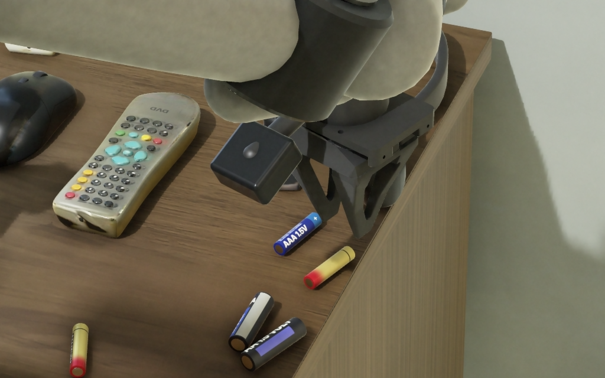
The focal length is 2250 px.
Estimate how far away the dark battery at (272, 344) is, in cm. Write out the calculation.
Physical span: about 5.1 cm
Edges: (242, 365), (303, 323)
Span in the image = sqrt((303 - 242)^2 + (365 - 323)^2) = 74 px
Depth = focal length * physical span / span in the image = 2250 * 5.1 / 74 = 155.1 cm
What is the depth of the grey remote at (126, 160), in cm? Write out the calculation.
Physical span: about 5.1 cm
Edges: (102, 141), (156, 184)
Span in the image = sqrt((156 - 102)^2 + (184 - 141)^2) = 69 px
Depth = focal length * physical span / span in the image = 2250 * 5.1 / 69 = 166.3 cm
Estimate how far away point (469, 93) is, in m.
1.753
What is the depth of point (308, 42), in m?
1.043
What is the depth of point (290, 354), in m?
1.468
